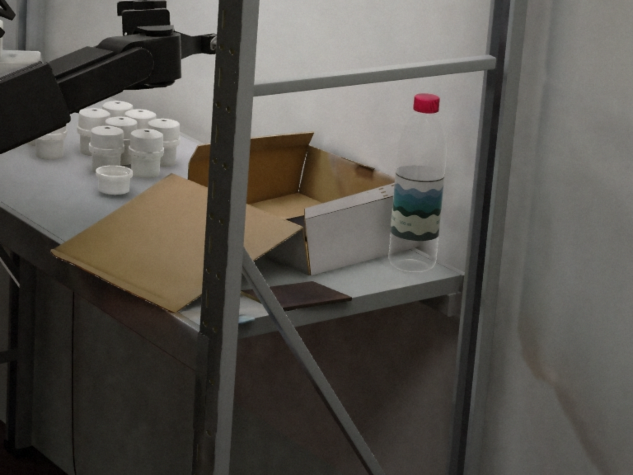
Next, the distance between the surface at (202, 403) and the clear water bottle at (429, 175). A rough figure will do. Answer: 0.4 meters
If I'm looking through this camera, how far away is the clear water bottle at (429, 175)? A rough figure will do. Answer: 2.4 meters
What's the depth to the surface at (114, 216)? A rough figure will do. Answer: 2.5 meters
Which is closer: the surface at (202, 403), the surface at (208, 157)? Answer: The surface at (202, 403)
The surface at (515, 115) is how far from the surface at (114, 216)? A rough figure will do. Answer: 0.5 meters
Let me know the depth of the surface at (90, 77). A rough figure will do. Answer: 2.4 meters
